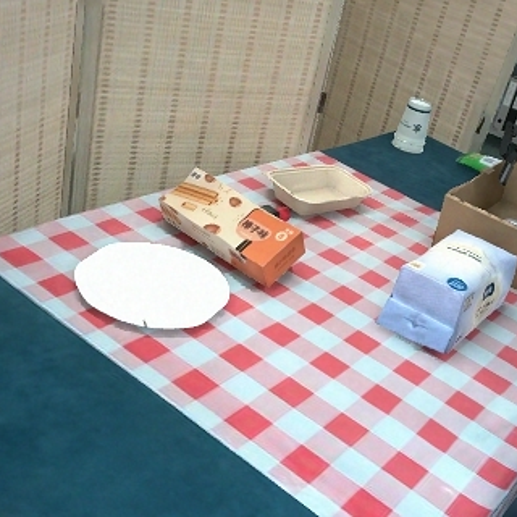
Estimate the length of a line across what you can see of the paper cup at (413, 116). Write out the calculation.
True size ≈ 10.5 cm
Edge pixels: (408, 143), (417, 98)
Apparent size = sqrt((417 - 408)^2 + (143 - 98)^2) = 46 px
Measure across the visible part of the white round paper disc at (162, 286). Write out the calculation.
True size ≈ 20.3 cm
Edge pixels: (74, 274), (229, 296)
Apparent size = sqrt((229 - 74)^2 + (296 - 274)^2) = 157 px
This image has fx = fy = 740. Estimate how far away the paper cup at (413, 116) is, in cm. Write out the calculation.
Depth = focal length * true size / apparent size = 740 * 10.5 / 46 = 168.9 cm
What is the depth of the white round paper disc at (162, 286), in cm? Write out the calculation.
Depth = focal length * true size / apparent size = 740 * 20.3 / 157 = 95.7 cm
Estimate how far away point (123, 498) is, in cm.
69.5
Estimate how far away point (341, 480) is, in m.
0.78
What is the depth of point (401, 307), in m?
1.04
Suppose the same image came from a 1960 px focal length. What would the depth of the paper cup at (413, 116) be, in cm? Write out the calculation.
Depth = focal length * true size / apparent size = 1960 * 10.5 / 46 = 447.4 cm
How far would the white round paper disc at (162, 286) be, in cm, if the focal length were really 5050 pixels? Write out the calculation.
Depth = focal length * true size / apparent size = 5050 * 20.3 / 157 = 653.0 cm
